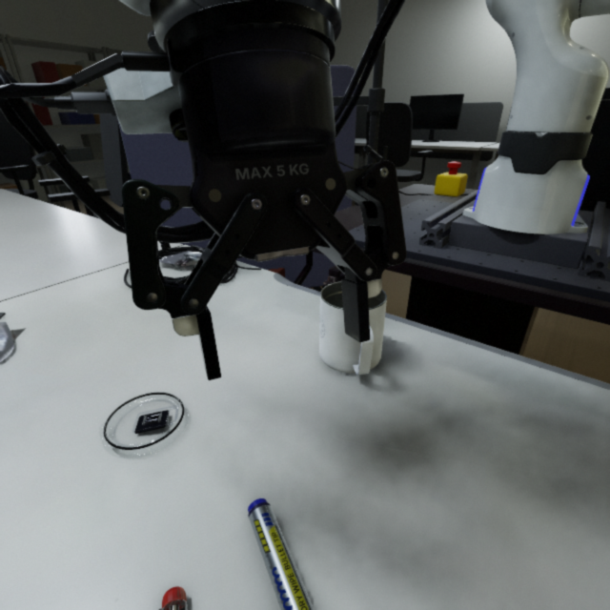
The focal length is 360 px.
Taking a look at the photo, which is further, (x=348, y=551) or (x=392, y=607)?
(x=348, y=551)

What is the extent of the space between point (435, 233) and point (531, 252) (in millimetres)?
149

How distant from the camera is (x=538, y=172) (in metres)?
0.521

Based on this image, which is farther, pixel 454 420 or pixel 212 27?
pixel 454 420

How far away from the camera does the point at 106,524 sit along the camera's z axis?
29.2 cm

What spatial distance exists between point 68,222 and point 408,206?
41.38 inches

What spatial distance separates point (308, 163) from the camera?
0.600 ft

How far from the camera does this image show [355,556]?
269 mm

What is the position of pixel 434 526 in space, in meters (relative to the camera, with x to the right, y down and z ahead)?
(0.105, 0.179, 0.287)

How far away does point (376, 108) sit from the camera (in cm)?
86.7

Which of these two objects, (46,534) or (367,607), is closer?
(367,607)

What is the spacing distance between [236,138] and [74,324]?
55.6cm

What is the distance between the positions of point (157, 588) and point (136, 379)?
9.92 inches

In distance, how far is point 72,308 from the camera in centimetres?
62.5

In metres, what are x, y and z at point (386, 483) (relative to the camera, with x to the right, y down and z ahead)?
(0.074, 0.162, 0.321)

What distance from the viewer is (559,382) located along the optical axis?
43.8 centimetres

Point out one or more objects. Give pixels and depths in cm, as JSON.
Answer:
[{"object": "marker pen", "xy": [269, 544], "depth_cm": 25.9}, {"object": "emergency stop box", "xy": [448, 181], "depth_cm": 105.6}, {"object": "small plastic bag", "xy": [193, 256], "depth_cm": 78.9}]

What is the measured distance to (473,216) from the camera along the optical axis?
0.628 metres
